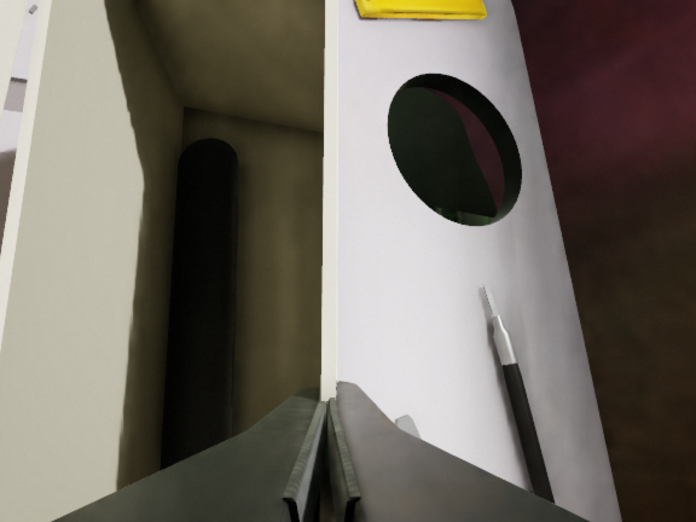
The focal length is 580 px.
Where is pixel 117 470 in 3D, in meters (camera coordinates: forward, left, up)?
(0.143, 0.058, -0.053)

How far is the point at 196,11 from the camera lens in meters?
0.165

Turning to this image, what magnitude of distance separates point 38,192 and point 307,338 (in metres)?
0.104

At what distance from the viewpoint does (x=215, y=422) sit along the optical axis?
181 millimetres

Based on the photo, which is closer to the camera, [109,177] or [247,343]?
[109,177]

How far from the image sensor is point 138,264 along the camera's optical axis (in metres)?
0.163

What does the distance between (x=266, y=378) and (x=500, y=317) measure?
4.90 inches

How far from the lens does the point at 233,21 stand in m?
0.166

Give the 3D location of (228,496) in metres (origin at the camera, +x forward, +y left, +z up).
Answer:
(0.048, 0.010, -0.020)

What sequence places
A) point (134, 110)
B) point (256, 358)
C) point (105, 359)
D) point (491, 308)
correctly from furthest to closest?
point (491, 308) > point (256, 358) > point (134, 110) > point (105, 359)

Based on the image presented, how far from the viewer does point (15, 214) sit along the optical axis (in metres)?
0.101

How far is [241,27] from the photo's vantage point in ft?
0.551

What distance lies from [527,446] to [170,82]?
20.6cm

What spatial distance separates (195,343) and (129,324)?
36 millimetres

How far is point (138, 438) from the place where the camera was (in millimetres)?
159

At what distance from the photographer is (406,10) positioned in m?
0.296

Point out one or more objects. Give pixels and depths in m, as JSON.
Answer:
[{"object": "dark grey strip", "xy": [197, 383], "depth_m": 0.184}]

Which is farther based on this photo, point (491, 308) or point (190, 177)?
point (491, 308)
